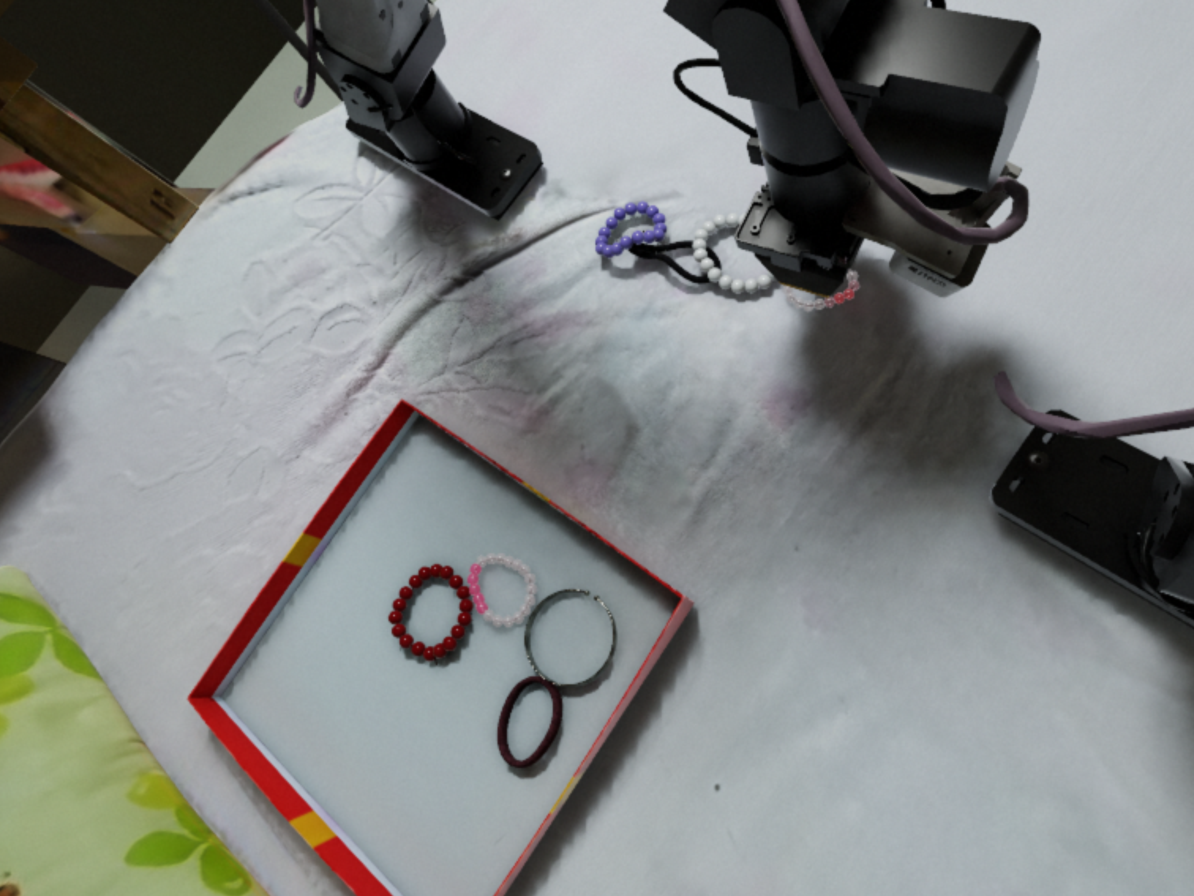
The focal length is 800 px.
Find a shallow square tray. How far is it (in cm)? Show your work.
Pixel: (420, 828)
Endpoints: (311, 846), (552, 501)
Span in the image = √((552 − 311)² + (846 − 501)²) = 421 px
Actual span ≈ 27.6 cm
Depth = focal length × actual span / span in the image = 800 × 27.6 / 421 = 52.4 cm
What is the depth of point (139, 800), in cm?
55.2
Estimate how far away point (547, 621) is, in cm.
54.8
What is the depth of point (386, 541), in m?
0.607
